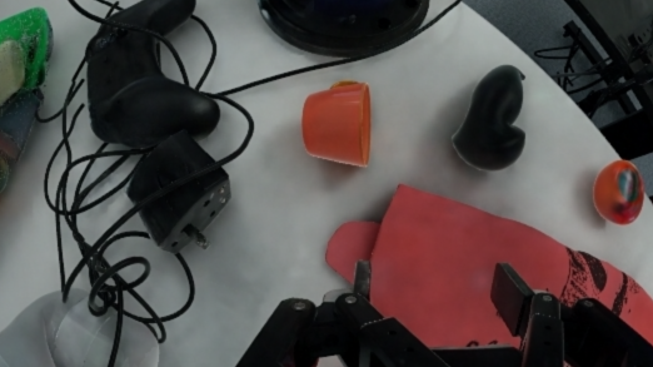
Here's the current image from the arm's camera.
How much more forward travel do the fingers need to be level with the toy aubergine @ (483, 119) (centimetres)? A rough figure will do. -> Ignoring sideways offset, the toy aubergine @ (483, 119) is ahead of the fingertips along the tool axis by 8 cm.
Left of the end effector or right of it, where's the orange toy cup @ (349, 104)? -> Aligning the TCP with the orange toy cup @ (349, 104) requires a shift to the left.
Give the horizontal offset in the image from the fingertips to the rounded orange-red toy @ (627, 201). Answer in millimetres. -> The left/right gap between the gripper fingers and the rounded orange-red toy @ (627, 201) measures 197 mm to the right.
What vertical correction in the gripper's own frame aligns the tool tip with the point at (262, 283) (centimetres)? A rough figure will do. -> The TCP, moving up or down in the end effector's frame to center on the point at (262, 283), needs to go 3 cm down.
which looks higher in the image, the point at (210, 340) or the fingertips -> The fingertips are higher in the image.
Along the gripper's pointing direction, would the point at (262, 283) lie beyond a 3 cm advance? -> Yes.
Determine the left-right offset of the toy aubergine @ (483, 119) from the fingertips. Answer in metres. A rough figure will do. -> To be in line with the toy aubergine @ (483, 119), the fingertips should slide 0.05 m to the right.
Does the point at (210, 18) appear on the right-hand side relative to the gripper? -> No.
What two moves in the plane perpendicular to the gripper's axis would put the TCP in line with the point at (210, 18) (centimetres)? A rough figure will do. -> To center the point at (210, 18) on the tool axis, the gripper moves 18 cm to the left and 19 cm up.
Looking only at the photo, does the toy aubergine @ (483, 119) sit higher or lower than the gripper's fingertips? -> In the photo, the toy aubergine @ (483, 119) appears higher than the gripper's fingertips.
